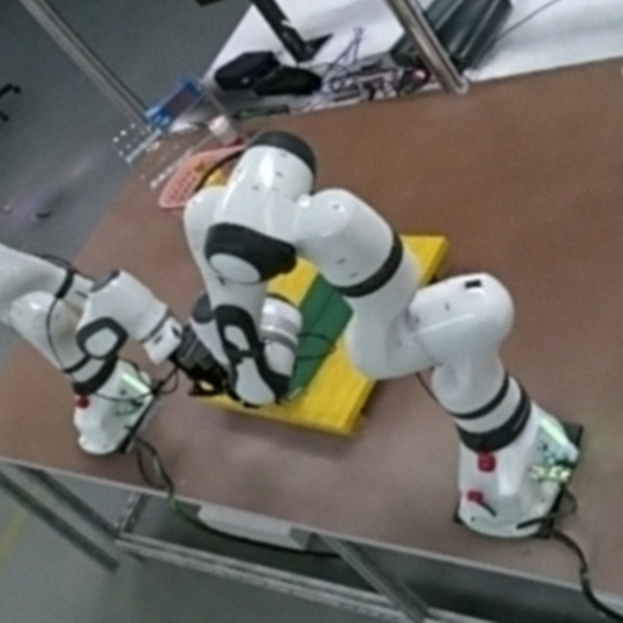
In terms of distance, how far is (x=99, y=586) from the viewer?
3.157m

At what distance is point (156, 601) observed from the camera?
298.2cm

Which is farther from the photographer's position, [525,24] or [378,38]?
[378,38]

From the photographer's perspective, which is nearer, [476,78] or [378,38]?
[476,78]

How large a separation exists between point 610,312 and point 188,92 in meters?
1.500

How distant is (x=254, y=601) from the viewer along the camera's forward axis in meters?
2.782

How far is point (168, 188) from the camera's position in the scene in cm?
261.3

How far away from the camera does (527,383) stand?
178.2 centimetres

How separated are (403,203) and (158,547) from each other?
51.11 inches

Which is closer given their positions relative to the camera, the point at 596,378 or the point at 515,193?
the point at 596,378

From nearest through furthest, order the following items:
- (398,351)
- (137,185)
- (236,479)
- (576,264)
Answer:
(398,351) < (576,264) < (236,479) < (137,185)

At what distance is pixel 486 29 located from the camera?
2523 millimetres

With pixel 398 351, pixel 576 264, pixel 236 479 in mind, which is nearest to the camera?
pixel 398 351

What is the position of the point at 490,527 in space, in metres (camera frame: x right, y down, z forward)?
(0.277, 0.334, 1.614)

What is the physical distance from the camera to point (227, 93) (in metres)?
3.201

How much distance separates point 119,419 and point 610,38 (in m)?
1.419

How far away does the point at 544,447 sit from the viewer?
1.581 metres

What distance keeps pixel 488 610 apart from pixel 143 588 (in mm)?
1130

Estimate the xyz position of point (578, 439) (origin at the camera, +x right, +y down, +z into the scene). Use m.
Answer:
(0.423, 0.201, 1.646)

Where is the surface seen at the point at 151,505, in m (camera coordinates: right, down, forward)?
(-0.519, 0.624, 3.263)

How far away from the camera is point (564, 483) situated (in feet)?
5.279

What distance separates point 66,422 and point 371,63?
1.273 meters

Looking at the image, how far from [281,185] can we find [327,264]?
119 millimetres
